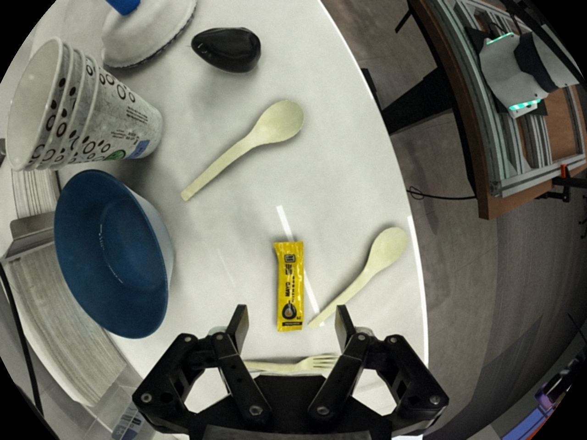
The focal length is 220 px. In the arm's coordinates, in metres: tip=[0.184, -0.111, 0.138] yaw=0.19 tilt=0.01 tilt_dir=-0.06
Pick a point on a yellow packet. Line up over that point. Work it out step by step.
Yellow packet: pixel (286, 286)
Going straight down, the gripper lands at: (291, 282)
Gap right in the image ≈ -0.005 m
Gap up in the image ≈ -0.004 m
Image right, in the arm's axes = (cos(yaw), sin(yaw)) = (cos(0.19), sin(0.19)) = (0.982, 0.189)
Image up, in the arm's axes = (-sin(yaw), cos(yaw)) = (-0.189, 0.982)
Move = gap right * image right + gap up * image up = -0.005 * (0.982, 0.189) + (-0.004) * (-0.189, 0.982) = (-0.004, -0.005) m
Target = tip + move = (0.184, -0.111) + (-0.004, -0.005) = (0.180, -0.116) m
Distance to move = sqrt((-0.004)^2 + (-0.005)^2) = 0.006 m
Lined up already (within 0.02 m)? 0.006 < 0.02, so yes
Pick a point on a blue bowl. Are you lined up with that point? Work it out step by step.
Blue bowl: pixel (130, 302)
Going straight down, the gripper lands at: (291, 282)
Gap right in the image ≈ -0.195 m
Gap up in the image ≈ -0.033 m
Image right, in the arm's axes = (cos(yaw), sin(yaw)) = (cos(0.19), sin(0.19)) = (0.982, 0.189)
Image up, in the arm's axes = (-sin(yaw), cos(yaw)) = (-0.189, 0.982)
Move = gap right * image right + gap up * image up = -0.195 * (0.982, 0.189) + (-0.033) * (-0.189, 0.982) = (-0.185, -0.069) m
Target = tip + move = (0.184, -0.111) + (-0.185, -0.069) = (-0.001, -0.180) m
Distance to move = sqrt((-0.185)^2 + (-0.069)^2) = 0.197 m
Lined up (within 0.02 m)? 0.197 >= 0.02, so no
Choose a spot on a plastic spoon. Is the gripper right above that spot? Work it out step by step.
Plastic spoon: pixel (284, 112)
Going straight down, the gripper lands at: (291, 282)
Gap right in the image ≈ -0.006 m
Gap up in the image ≈ 0.165 m
Image right, in the arm's axes = (cos(yaw), sin(yaw)) = (cos(0.19), sin(0.19)) = (0.982, 0.189)
Image up, in the arm's axes = (-sin(yaw), cos(yaw)) = (-0.189, 0.982)
Move = gap right * image right + gap up * image up = -0.006 * (0.982, 0.189) + 0.165 * (-0.189, 0.982) = (-0.037, 0.161) m
Target = tip + move = (0.184, -0.111) + (-0.037, 0.161) = (0.147, 0.050) m
Distance to move = sqrt((-0.037)^2 + 0.161^2) = 0.165 m
Lined up (within 0.02 m)? 0.165 >= 0.02, so no
